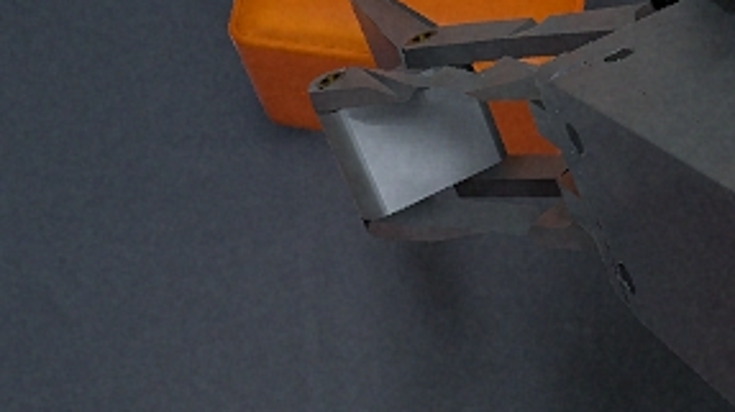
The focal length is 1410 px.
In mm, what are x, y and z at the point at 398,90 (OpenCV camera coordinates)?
(5, -20, 239)

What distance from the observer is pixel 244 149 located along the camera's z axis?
18.30 inches

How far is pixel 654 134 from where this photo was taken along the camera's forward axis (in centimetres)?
16.3

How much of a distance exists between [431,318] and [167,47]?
0.423ft

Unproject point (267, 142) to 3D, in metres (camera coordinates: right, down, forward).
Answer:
(-0.033, -0.021, 0.465)

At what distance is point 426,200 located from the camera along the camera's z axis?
0.260 metres

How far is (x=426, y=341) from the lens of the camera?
1.452 feet

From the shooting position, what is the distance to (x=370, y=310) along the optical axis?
0.447m

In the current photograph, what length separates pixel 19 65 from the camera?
480 mm

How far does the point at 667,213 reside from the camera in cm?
16.9

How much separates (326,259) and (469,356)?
0.055 metres

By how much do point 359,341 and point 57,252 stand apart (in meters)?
0.103

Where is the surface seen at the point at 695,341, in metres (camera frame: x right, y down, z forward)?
(0.043, 0.018, 0.183)

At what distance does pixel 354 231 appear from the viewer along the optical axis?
45.4 cm

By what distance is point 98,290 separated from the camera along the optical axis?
1.496 feet
